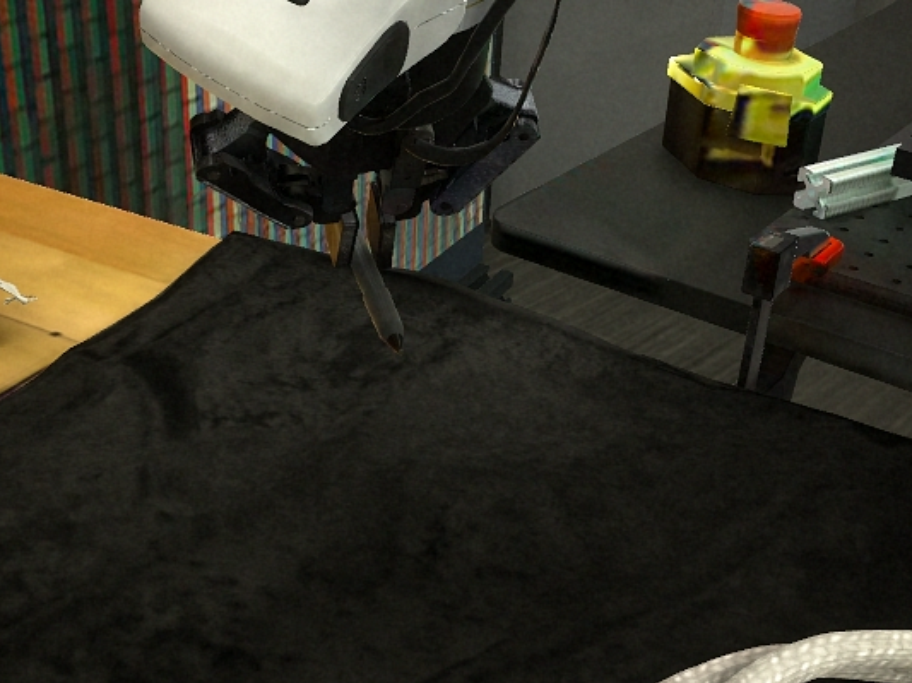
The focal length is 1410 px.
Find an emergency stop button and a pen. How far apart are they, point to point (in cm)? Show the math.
Emergency stop button: pixel (755, 134), depth ≈ 90.2 cm
Pen: pixel (382, 322), depth ≈ 54.3 cm
Gap in the image plane ≈ 25.0 cm
Depth gap = 90.2 - 54.3 = 35.9 cm
Distance = sqrt(gap in the image plane^2 + depth gap^2) = sqrt(25.0^2 + 35.9^2) = 43.7 cm
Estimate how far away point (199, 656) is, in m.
0.52
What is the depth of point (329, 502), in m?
0.61
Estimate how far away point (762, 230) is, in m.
0.84
